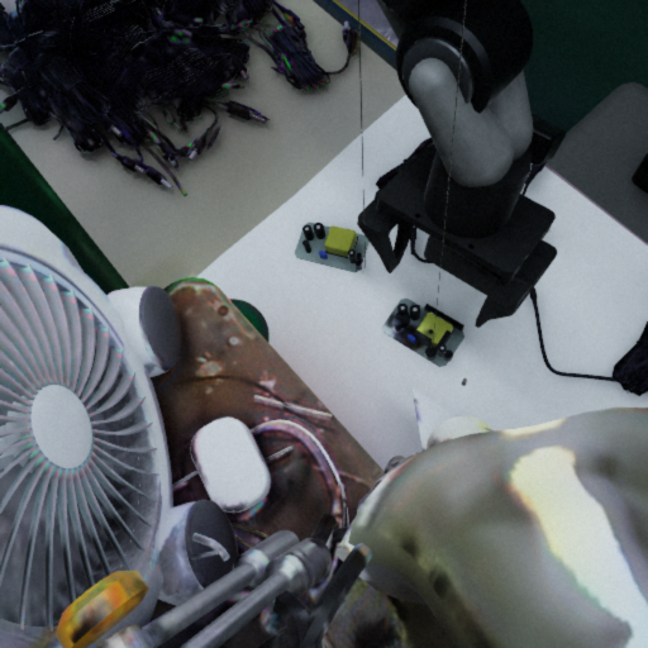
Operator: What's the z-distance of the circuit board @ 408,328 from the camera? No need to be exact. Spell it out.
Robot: fifty-five centimetres
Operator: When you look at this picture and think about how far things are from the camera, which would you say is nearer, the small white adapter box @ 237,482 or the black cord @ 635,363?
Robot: the small white adapter box
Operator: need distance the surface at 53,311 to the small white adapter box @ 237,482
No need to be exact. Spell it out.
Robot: seventeen centimetres
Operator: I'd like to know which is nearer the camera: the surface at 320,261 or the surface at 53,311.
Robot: the surface at 53,311
